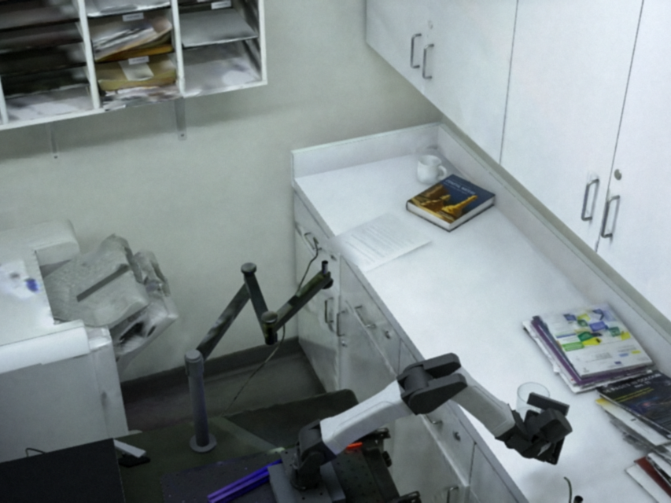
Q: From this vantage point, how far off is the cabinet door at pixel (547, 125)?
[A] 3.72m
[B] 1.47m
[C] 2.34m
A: [C] 2.34m
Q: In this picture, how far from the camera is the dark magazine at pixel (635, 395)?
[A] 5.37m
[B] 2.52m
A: [B] 2.52m
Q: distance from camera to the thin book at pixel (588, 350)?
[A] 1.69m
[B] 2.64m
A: [B] 2.64m
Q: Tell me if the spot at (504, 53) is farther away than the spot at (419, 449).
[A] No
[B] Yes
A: [A] No
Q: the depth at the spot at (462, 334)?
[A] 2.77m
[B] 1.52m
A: [A] 2.77m
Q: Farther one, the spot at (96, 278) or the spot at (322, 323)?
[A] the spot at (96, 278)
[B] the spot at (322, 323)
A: [B] the spot at (322, 323)
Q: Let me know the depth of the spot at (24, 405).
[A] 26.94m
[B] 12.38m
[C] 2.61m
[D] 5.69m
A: [C] 2.61m
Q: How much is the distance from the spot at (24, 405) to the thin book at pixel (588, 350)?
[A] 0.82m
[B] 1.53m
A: [B] 1.53m
